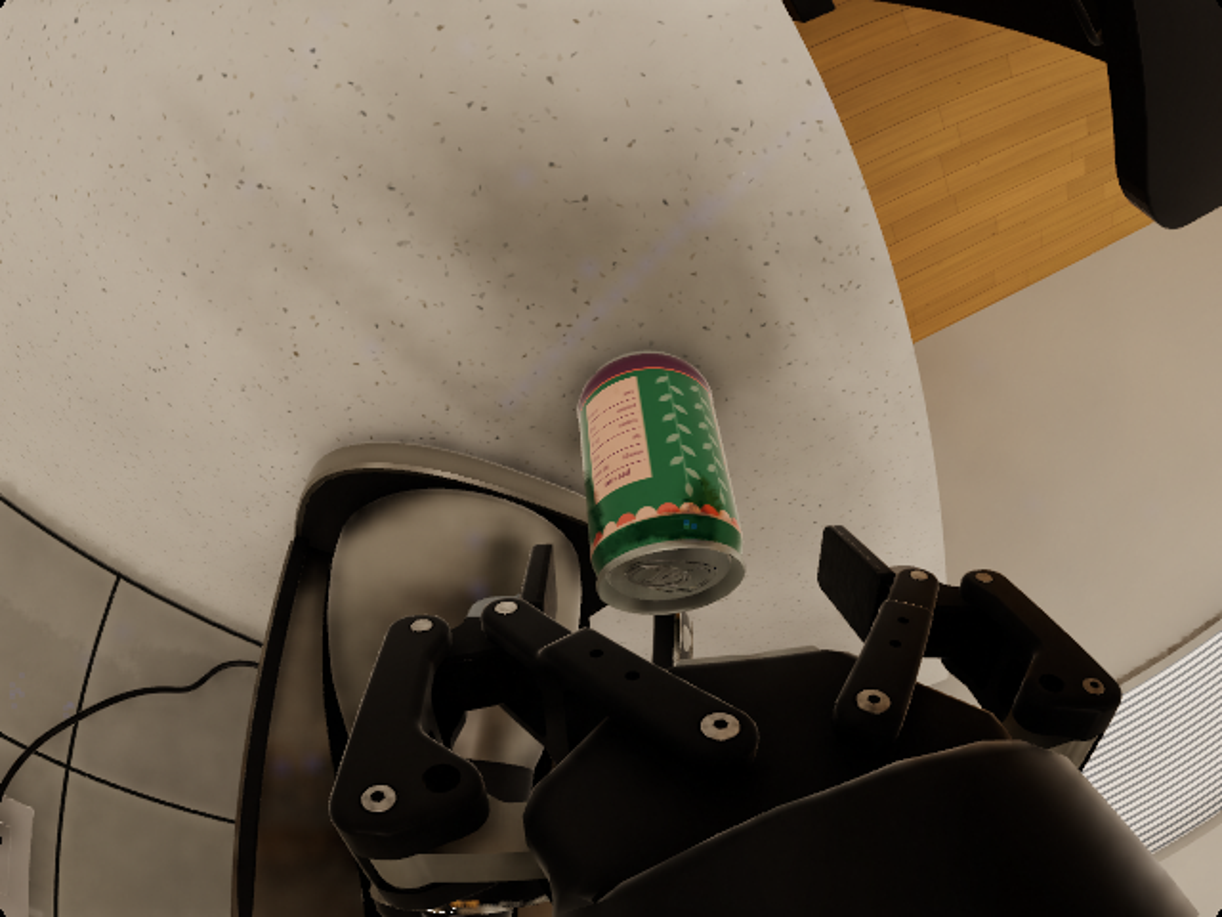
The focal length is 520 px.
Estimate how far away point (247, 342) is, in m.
0.186
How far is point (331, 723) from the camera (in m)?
0.281
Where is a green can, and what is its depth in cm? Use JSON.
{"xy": [644, 490], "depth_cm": 16.4}
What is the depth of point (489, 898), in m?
0.157
